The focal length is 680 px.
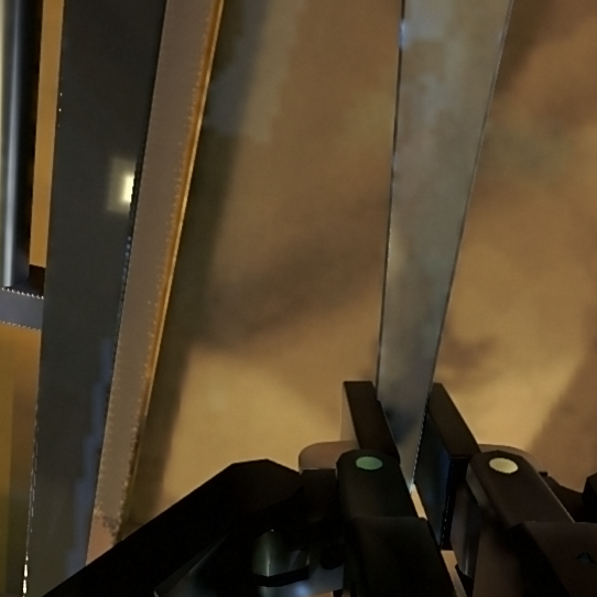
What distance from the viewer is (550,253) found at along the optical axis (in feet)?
0.976

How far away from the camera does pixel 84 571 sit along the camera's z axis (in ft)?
0.296

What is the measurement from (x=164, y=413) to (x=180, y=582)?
260mm

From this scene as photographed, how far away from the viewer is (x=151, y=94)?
0.439 feet

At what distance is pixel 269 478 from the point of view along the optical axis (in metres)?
0.115

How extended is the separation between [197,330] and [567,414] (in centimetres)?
18.6

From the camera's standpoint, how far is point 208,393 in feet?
1.108

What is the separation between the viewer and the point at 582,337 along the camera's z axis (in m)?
0.320

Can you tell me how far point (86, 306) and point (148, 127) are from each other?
47 millimetres

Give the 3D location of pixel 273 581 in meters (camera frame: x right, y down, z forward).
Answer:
(-0.005, 0.048, 0.115)

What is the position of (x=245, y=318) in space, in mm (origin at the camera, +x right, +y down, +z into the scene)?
(-26, 10, 314)

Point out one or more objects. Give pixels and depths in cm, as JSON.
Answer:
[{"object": "metal utensil", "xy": [434, 167], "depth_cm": 13.3}]

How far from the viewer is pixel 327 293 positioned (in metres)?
0.307

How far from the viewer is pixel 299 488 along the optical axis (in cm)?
11.3
